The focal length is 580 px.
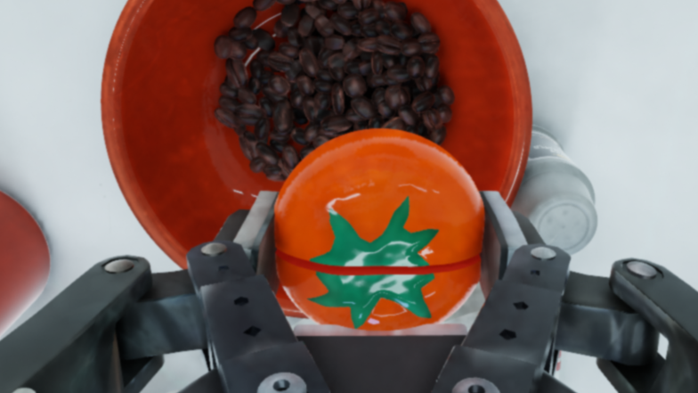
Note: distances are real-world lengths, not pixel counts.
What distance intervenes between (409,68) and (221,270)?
149 mm

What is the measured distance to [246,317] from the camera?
0.096 metres

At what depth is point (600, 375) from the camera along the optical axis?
1.068ft

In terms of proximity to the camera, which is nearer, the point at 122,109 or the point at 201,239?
the point at 122,109

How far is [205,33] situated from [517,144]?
137mm

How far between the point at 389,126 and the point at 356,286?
0.416ft

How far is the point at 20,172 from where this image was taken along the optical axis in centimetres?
29.3

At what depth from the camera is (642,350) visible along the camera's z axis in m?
0.118

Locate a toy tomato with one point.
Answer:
(385, 249)

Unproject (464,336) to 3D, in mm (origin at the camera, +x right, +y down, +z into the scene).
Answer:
(20, 24, 99)

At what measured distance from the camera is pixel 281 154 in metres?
0.279

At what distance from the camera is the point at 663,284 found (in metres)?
0.112

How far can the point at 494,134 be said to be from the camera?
23.6 centimetres

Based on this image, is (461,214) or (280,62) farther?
(280,62)

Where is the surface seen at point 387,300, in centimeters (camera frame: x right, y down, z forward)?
(1.0, 2.6, 14.5)

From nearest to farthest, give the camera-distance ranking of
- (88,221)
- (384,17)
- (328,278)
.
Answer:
(328,278) → (384,17) → (88,221)

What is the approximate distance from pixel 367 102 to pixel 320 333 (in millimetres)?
168

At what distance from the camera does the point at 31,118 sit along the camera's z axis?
28.3 cm
